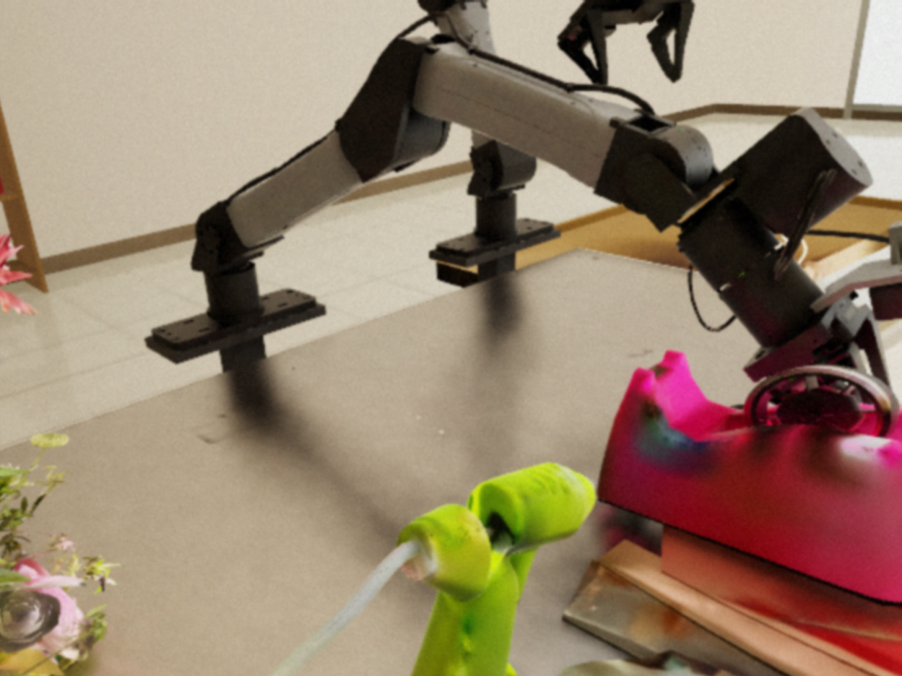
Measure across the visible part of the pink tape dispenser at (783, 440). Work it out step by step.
Physical size ≈ 12.8 cm
Edges: (742, 553), (812, 365)
Size in pixels = sqrt((812 - 742)^2 + (553 - 365)^2) = 201 px
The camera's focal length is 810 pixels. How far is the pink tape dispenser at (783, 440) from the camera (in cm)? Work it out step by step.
Depth = focal length * physical size / size in pixels = 810 * 12.8 / 201 = 51.6 cm
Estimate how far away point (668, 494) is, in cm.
55.2
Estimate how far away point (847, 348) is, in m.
0.558
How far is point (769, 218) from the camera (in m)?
0.568
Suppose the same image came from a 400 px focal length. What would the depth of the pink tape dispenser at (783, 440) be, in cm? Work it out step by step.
Depth = focal length * physical size / size in pixels = 400 * 12.8 / 201 = 25.5 cm
